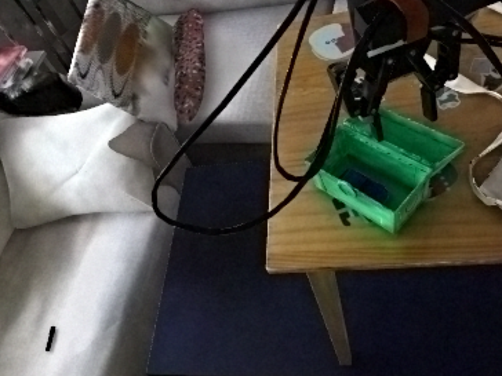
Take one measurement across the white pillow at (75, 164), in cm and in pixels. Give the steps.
Real span ≈ 32.3 cm
Edge pixels: (68, 114), (83, 213)
Apparent span = √((83 - 68)² + (213 - 114)²) = 100 px
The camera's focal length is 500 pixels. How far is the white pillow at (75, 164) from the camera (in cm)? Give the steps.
Distance = focal length × real span / apparent span = 500 × 32.3 / 100 = 161.5 cm
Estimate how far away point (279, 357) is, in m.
1.095
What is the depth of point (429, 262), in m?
0.588
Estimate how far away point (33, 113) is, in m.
1.739
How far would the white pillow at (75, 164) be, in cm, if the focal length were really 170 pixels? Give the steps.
Distance = focal length × real span / apparent span = 170 × 32.3 / 100 = 54.9 cm
